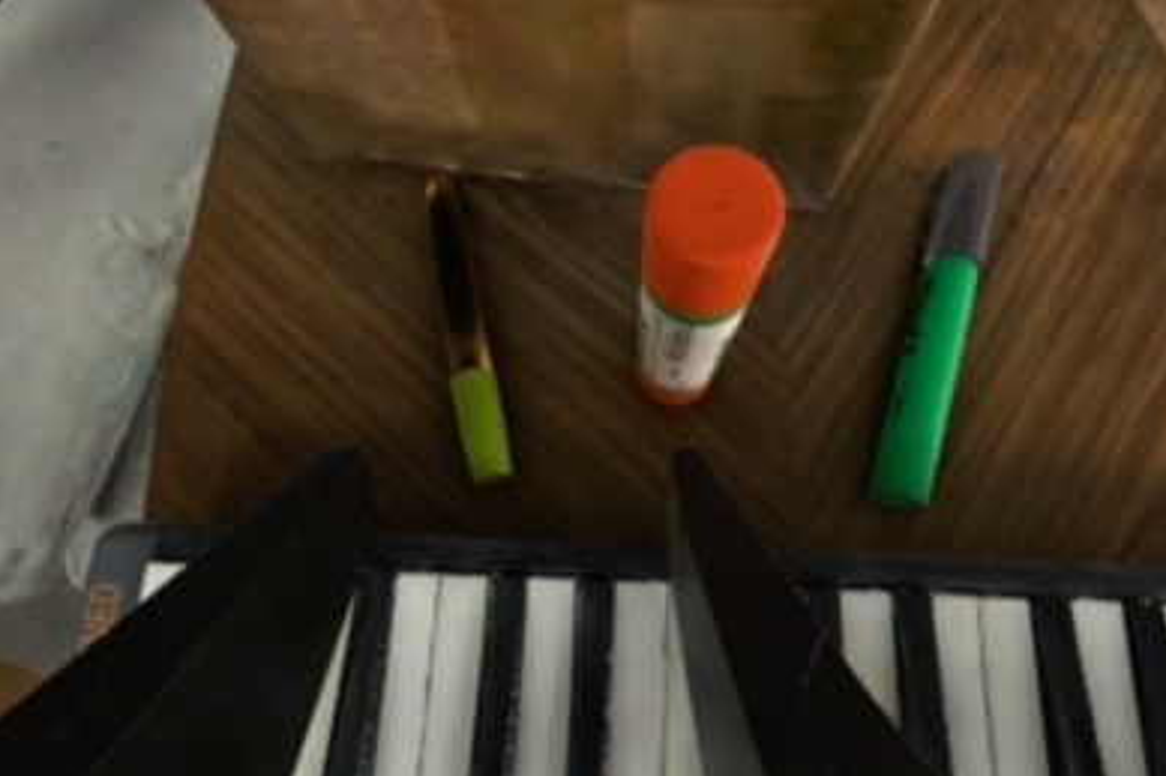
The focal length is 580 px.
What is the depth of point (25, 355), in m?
0.443
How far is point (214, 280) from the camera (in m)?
0.215
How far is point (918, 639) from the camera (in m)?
0.137
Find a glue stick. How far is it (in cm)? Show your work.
Position in the image: (666, 355)
Edge pixels: (638, 332), (722, 356)
Span in the image = sqrt((722 - 638)^2 + (356 - 332)^2) = 87 px
Actual span: about 2.4 cm
Depth = focal length * actual span / span in the image = 580 * 2.4 / 87 = 16.0 cm
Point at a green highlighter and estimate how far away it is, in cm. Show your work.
Position in the image: (927, 399)
Edge pixels: (896, 506), (952, 252)
Span in the image = sqrt((952 - 896)^2 + (506 - 252)^2) = 260 px
Actual span: about 8.7 cm
Depth = focal length * actual span / span in the image = 580 * 8.7 / 260 = 19.4 cm
